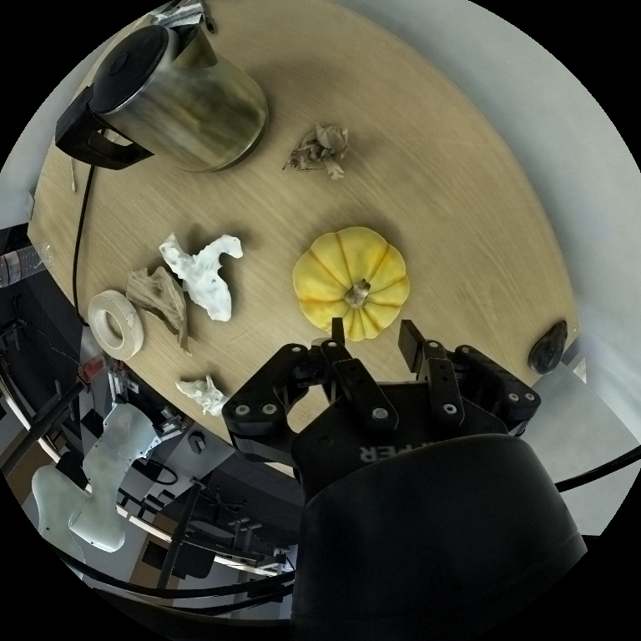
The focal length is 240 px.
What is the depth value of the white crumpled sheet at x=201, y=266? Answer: 0.278 m
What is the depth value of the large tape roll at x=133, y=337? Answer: 0.323 m
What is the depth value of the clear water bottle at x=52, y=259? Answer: 0.282 m
